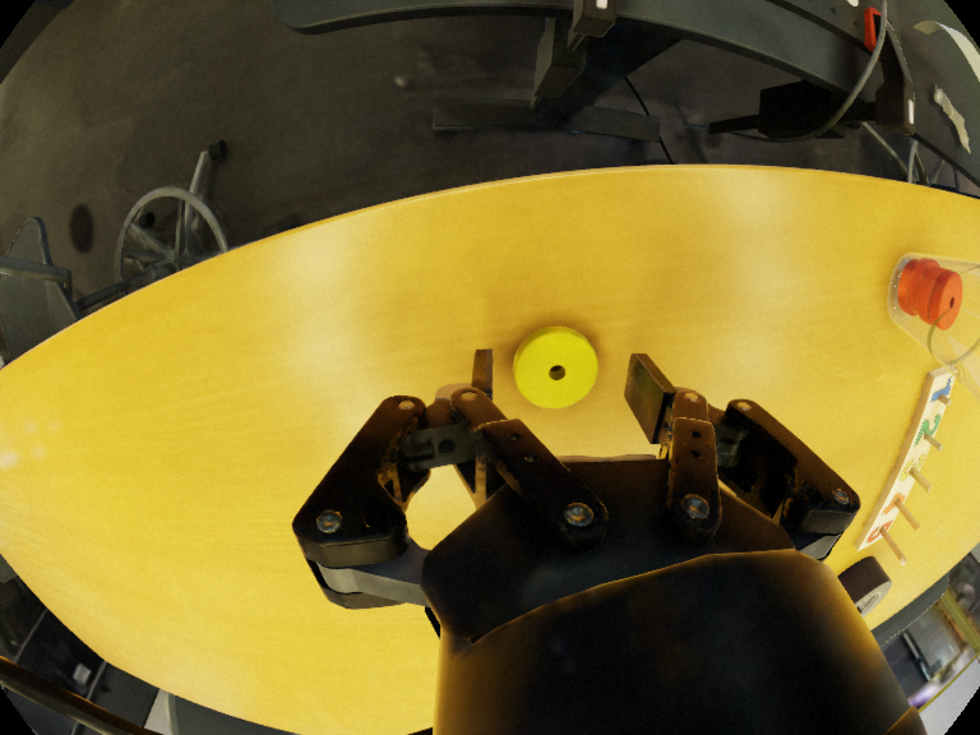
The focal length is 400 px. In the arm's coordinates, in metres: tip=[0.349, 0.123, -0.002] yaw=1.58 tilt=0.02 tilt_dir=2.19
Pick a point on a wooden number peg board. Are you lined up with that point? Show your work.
Wooden number peg board: at (909, 456)
Going straight down, the gripper lands at: (559, 363)
Offset right in the picture ≈ 0.350 m
Offset up in the picture ≈ -0.086 m
Picture right, in the arm's axes = (cos(yaw), sin(yaw)) = (cos(1.58), sin(1.58)) = (-0.009, 1.000)
Picture up, in the arm's axes = (-sin(yaw), cos(yaw)) = (-1.000, -0.009)
Move = offset right * picture right + offset up * picture up = 0.350 * (-0.009, 1.000) + (-0.086) * (-1.000, -0.009) = (0.083, 0.351) m
Goal = tip + move = (0.349, 0.123) + (0.083, 0.351) = (0.432, 0.474) m
Length of the move = sqrt(0.083^2 + 0.351^2) = 0.361 m
Lined up (within 0.02 m)? 0.361 >= 0.02, so no
